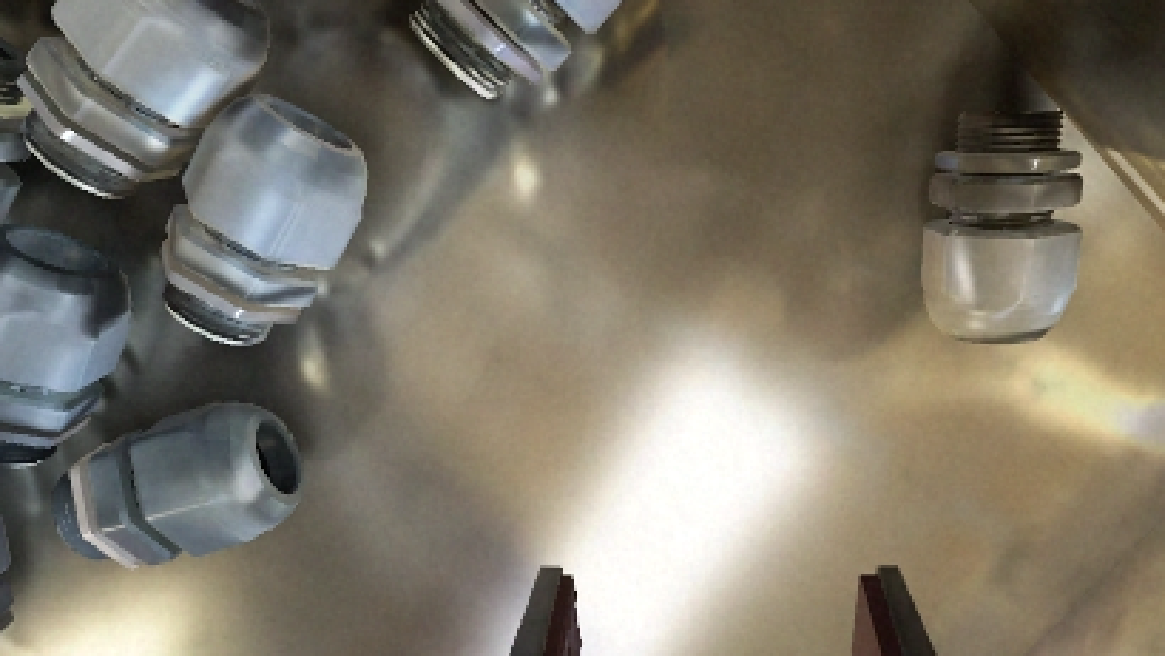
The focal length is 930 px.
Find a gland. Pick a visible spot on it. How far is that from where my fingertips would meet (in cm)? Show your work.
Where the fingertips would meet: pixel (718, 624), depth: about 15.6 cm
Gland: pixel (998, 157), depth: about 18.0 cm
Forward = object depth - fingertip depth = 18.0 - 15.6 = 2.4 cm
Right of the fingertips: about 5.5 cm
Down from the fingertips: about -8.6 cm
Straight-line distance = sqrt(forward^2 + right^2 + down^2) = sqrt(2.4^2 + 5.5^2 + (-8.6)^2) = 10.5 cm
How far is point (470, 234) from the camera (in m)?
0.205
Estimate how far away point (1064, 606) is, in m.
0.252
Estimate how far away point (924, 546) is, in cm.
24.2
